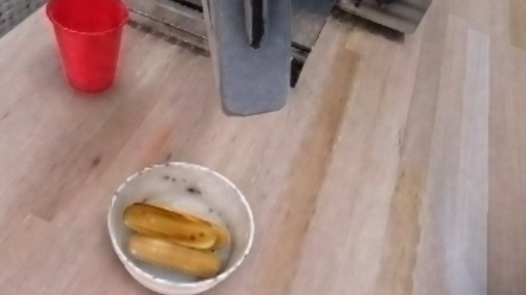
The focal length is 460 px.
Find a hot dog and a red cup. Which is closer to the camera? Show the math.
Hot dog: pixel (165, 255), depth ~ 35.9 cm
Red cup: pixel (83, 23), depth ~ 48.2 cm
Compare the depths: 35.9 < 48.2
Answer: hot dog
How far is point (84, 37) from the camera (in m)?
0.424
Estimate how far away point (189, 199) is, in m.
0.409
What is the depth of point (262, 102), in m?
0.238
